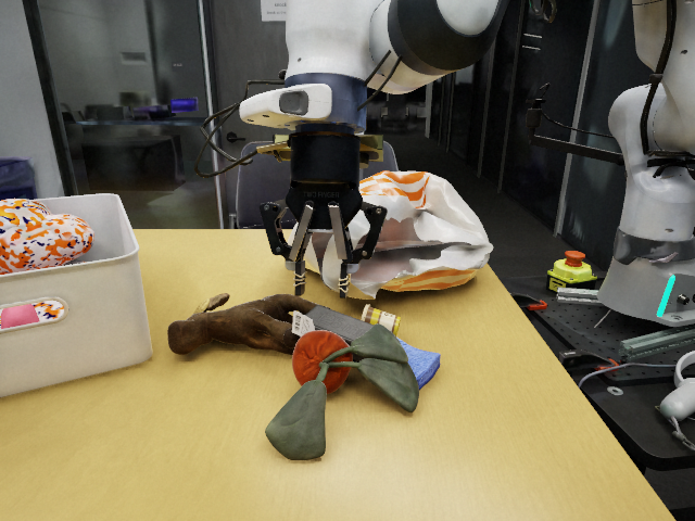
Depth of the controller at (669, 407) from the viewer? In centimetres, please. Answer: about 66.0cm
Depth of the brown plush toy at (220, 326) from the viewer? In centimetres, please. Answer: about 67.2cm
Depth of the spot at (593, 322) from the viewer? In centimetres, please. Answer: about 92.3cm
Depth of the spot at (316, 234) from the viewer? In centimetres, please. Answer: about 101.8cm
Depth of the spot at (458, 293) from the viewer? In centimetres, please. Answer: about 87.8cm
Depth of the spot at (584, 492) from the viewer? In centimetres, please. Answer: about 45.8cm
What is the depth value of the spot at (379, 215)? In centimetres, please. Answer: about 50.5cm
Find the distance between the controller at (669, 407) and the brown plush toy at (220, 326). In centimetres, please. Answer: about 63.1cm
